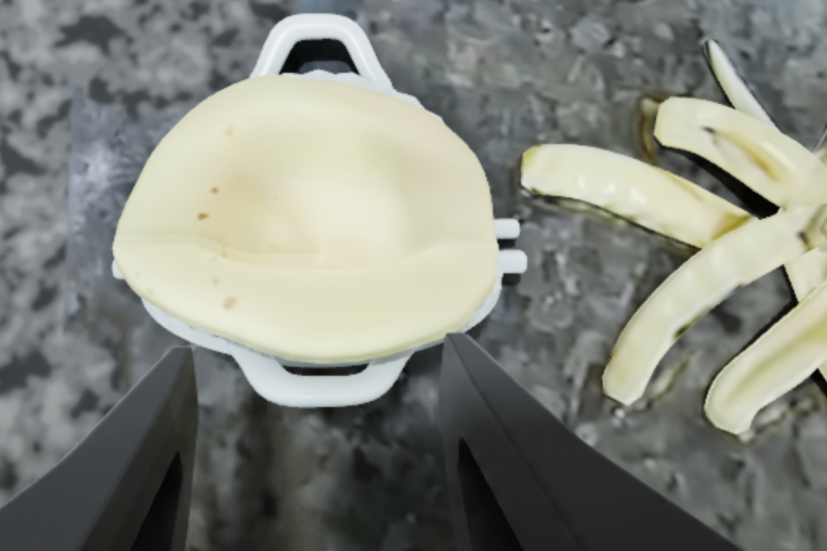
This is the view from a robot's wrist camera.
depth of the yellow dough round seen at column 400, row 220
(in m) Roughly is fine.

0.17m.

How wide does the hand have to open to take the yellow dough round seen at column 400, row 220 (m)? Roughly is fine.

0.08m.

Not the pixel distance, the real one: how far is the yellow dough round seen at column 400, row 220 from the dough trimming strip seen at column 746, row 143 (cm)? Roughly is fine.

8cm.

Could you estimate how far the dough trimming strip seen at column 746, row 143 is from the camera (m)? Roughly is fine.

0.17m.

